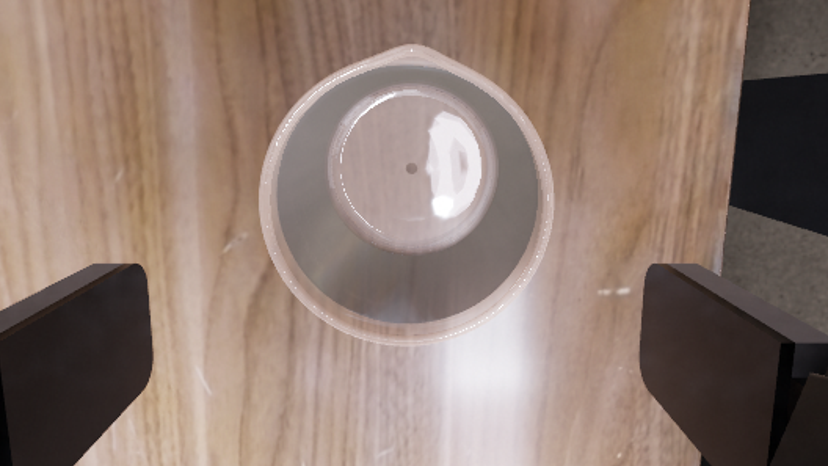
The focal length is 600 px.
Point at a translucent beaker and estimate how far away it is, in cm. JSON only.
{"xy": [433, 151], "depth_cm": 23.7}
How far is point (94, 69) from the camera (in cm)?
23.7
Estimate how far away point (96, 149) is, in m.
0.24
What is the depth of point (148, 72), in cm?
23.6
